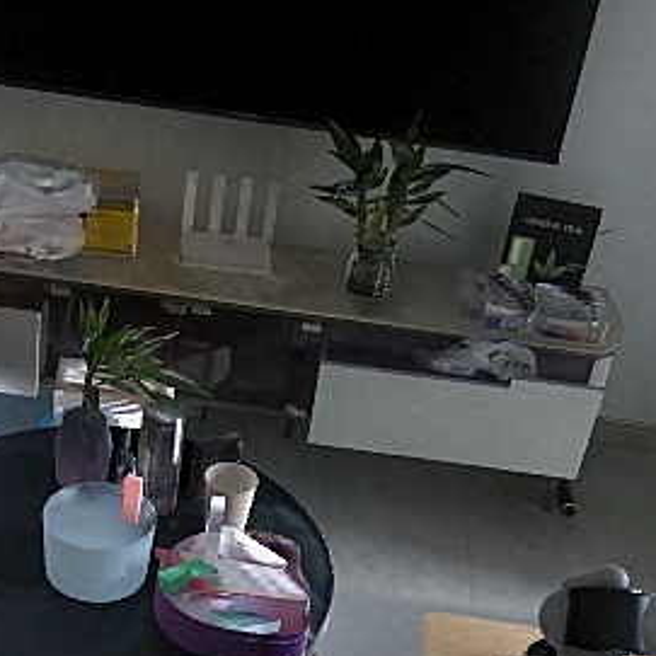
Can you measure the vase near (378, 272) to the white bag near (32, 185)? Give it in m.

That's roughly 0.76 meters.

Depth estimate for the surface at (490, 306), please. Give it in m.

Maybe 2.94 meters.

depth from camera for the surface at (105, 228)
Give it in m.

I'd say 2.98 meters.

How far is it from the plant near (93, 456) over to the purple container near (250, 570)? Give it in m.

Around 0.35 meters, point to point.

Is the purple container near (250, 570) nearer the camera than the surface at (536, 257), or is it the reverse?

It looks like the purple container near (250, 570) is nearer.

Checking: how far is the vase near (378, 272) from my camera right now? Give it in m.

The depth is 2.98 meters.

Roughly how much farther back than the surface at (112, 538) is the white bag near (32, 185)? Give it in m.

The gap is 0.82 meters.

